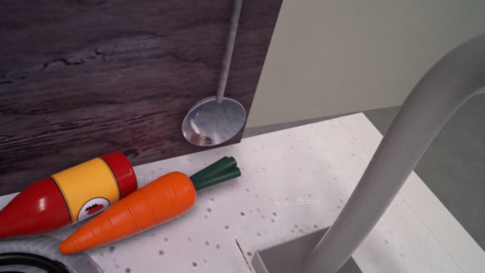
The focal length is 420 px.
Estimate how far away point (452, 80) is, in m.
0.154
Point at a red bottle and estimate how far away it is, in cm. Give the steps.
Position in the image: (89, 192)
Opposite edges: (54, 174), (74, 223)
Size in pixels = √((74 - 54)² + (223 - 174)²) = 53 px
True size ≈ 3.3 cm
Depth = focal length · true size / size in pixels = 420 · 3.3 / 53 = 26.2 cm
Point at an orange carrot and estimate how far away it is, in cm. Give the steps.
Position in the image: (141, 204)
Opposite edges: (59, 251), (236, 162)
Size in pixels = √((236 - 59)² + (251 - 162)²) = 198 px
True size ≈ 13.0 cm
Depth = focal length · true size / size in pixels = 420 · 13.0 / 198 = 27.6 cm
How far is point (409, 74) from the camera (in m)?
1.312
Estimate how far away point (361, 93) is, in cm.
128.2
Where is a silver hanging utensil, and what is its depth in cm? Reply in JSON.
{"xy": [200, 119], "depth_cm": 31.2}
